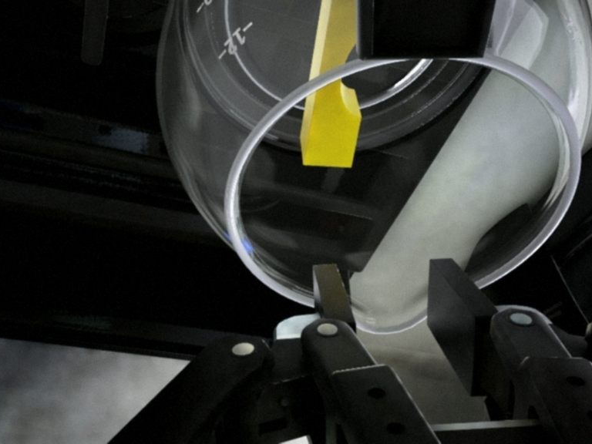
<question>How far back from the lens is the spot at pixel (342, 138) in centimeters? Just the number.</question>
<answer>27.2</answer>
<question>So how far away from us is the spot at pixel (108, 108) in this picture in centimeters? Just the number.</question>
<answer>36.1</answer>
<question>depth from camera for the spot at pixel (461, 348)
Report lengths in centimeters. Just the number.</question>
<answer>14.4</answer>
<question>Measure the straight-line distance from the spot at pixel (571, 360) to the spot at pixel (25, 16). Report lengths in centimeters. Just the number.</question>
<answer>32.6</answer>
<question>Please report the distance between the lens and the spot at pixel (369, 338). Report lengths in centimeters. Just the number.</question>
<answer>51.3</answer>
